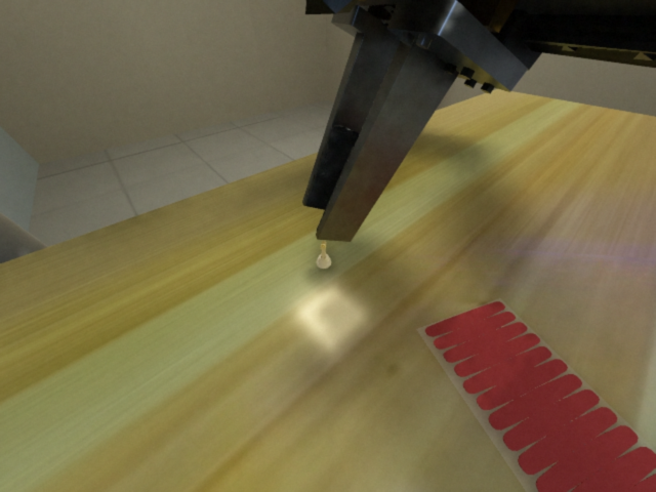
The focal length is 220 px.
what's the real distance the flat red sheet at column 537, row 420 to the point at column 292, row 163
31.0cm.

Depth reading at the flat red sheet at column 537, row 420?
10.6cm.

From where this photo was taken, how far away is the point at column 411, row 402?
11.2cm.

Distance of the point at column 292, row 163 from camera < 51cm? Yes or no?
Yes.

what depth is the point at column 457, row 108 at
46.5cm.

